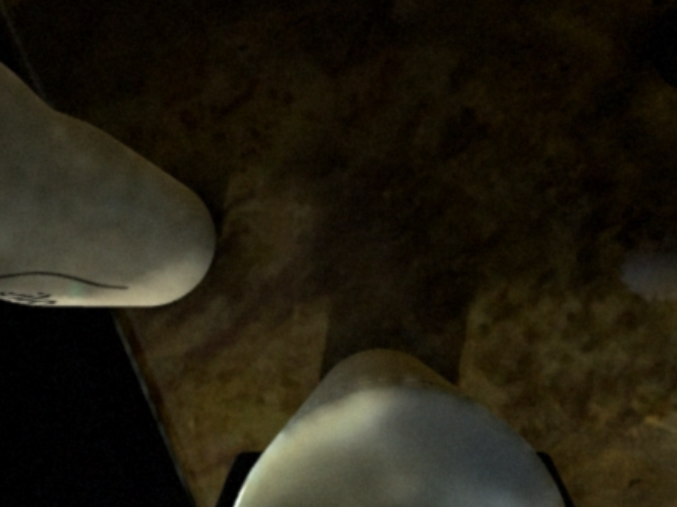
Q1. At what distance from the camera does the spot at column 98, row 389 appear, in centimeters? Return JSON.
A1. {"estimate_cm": 25.3}

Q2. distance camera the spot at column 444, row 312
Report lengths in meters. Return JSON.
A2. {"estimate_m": 0.259}

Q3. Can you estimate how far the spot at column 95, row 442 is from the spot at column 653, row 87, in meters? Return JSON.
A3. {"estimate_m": 0.266}

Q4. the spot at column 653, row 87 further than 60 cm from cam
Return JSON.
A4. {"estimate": false}

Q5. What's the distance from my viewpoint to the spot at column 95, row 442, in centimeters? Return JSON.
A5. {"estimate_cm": 25.2}

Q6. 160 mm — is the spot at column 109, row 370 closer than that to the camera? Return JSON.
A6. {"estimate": false}

